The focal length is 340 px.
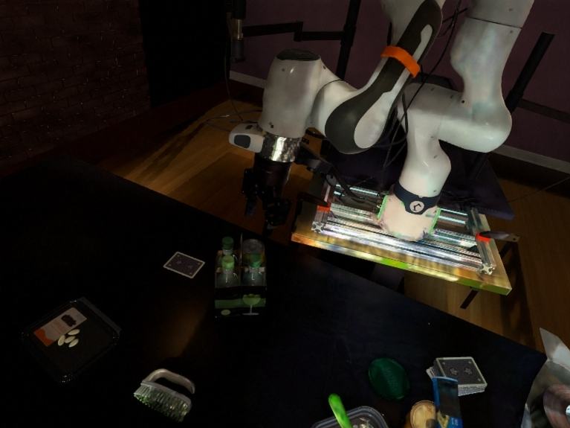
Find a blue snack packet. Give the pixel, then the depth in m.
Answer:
(452, 419), 0.584 m

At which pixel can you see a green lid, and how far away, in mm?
(392, 379), 701 mm

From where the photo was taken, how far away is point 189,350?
2.318ft

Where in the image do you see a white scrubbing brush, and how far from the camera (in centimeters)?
(180, 401), 59.3 centimeters

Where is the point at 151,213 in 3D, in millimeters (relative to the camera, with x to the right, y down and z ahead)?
(-412, -2, 1035)

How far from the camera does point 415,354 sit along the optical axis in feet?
2.493

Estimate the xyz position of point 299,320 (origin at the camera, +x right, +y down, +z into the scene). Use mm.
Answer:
(33, 252, 795)

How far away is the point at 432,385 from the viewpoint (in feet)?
2.324

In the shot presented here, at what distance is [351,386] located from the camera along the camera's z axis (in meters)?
0.686

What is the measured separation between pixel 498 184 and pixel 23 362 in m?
1.502

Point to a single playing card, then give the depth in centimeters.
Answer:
(180,263), 88.7 centimeters

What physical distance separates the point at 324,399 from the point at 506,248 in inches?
27.58

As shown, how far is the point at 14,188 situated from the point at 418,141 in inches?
47.01

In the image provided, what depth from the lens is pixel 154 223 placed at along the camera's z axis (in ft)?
3.279

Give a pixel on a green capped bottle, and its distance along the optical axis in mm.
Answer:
(249,278), 731 mm

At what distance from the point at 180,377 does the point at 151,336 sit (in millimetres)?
128

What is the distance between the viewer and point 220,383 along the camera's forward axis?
66.2cm

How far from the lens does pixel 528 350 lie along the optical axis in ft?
2.634

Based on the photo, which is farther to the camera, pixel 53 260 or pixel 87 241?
pixel 87 241

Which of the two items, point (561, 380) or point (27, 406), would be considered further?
point (561, 380)

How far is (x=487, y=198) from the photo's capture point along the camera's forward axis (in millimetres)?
1181

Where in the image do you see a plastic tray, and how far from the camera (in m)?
(63, 362), 0.655 m

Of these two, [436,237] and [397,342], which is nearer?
[397,342]
